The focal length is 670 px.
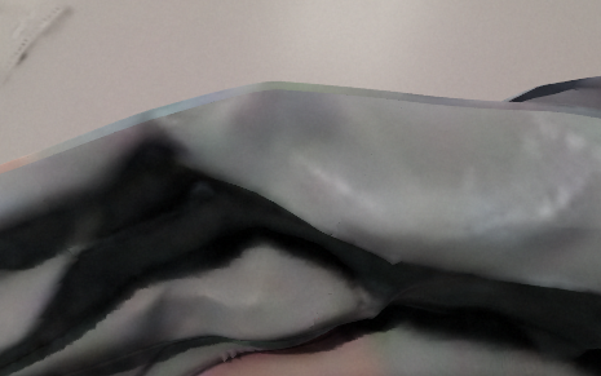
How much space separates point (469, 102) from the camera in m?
0.131

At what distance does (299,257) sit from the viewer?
0.205 meters

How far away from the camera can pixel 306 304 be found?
0.197 m

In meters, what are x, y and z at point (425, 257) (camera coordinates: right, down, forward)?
(0.022, 0.013, 0.123)

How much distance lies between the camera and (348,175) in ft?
0.415

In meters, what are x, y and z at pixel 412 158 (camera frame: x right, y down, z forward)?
(0.020, -0.005, 0.122)

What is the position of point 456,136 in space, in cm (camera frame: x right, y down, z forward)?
(2.8, -0.9, 12.6)

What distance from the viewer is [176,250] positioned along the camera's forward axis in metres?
0.189

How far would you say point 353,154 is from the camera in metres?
0.127

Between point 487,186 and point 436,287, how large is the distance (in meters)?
0.108

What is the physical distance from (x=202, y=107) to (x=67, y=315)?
0.241ft

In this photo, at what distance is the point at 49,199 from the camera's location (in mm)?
124

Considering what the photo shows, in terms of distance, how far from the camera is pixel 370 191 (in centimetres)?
12.2

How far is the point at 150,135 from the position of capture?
122 millimetres
